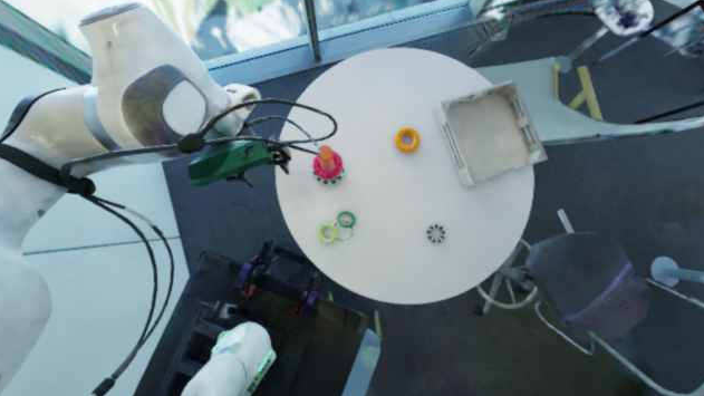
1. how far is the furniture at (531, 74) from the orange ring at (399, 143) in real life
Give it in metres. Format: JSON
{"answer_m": 1.56}
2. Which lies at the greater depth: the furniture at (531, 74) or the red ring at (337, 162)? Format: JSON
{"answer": "furniture"}
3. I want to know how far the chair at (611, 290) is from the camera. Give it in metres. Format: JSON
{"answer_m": 1.07}
